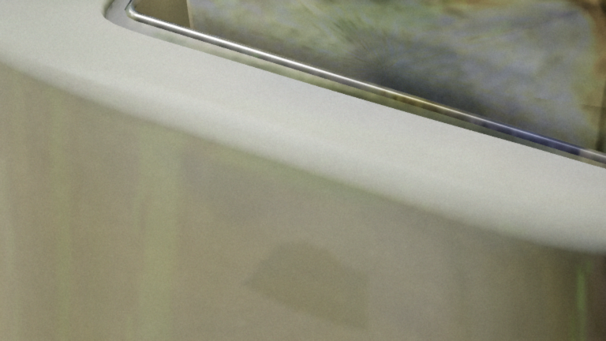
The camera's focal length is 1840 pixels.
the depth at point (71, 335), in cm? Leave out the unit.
51.4
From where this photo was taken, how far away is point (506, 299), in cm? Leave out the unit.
42.1
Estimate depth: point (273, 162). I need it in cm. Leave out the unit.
43.5
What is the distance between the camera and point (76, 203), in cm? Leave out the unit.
48.2
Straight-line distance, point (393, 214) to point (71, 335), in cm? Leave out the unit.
12.9
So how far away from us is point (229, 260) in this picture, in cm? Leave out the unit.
46.3
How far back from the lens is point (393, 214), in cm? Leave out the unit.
42.4
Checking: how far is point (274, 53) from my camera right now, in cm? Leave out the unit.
46.1
